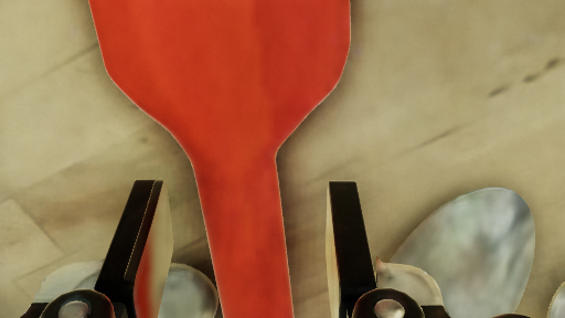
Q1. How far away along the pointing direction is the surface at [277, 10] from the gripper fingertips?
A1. roughly 6 millimeters

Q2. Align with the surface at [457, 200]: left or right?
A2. right

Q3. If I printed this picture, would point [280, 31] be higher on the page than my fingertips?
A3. yes

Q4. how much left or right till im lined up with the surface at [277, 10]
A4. right by 7 millimeters

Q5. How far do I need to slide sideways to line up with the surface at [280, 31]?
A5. right by 8 millimeters

